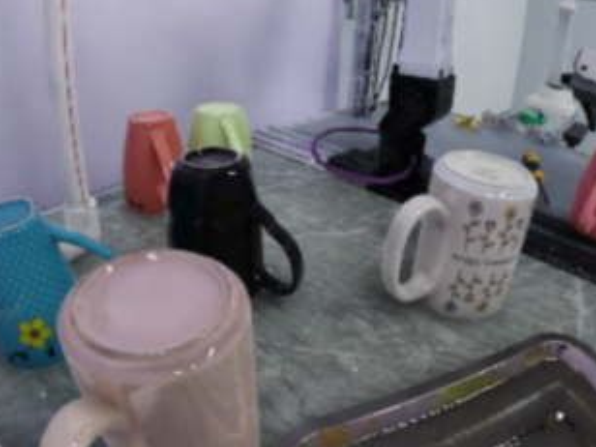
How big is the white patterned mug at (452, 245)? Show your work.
Physical size ~ 14.0 cm
Opposite edges: (431, 309), (483, 152)
Size in the image = sqrt((483 - 431)**2 + (309 - 152)**2) = 165 px
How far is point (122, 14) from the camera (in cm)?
49.8
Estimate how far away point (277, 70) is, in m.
0.772
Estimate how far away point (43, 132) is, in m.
0.470
